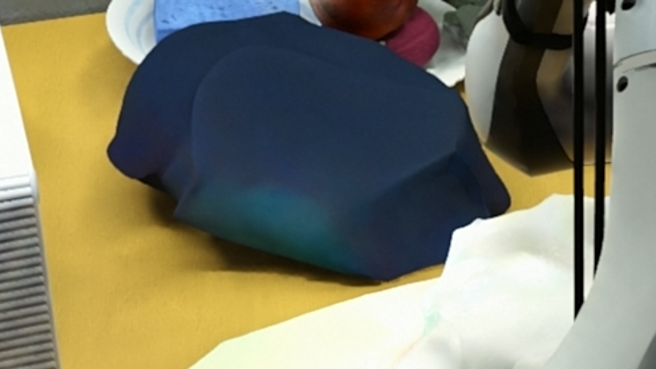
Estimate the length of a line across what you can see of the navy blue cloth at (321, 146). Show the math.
True size ≈ 26.9 cm
Edge pixels: (128, 82), (508, 209)
Size in the image = √((508 − 128)² + (209 − 82)²) = 401 px
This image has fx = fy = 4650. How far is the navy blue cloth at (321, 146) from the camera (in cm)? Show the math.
Depth = focal length × true size / size in the image = 4650 × 26.9 / 401 = 311.9 cm
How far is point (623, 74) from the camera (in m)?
1.979
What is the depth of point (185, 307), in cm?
295.6
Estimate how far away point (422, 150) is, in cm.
293.8
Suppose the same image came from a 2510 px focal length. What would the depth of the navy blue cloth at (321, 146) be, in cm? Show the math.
Depth = focal length × true size / size in the image = 2510 × 26.9 / 401 = 168.4 cm
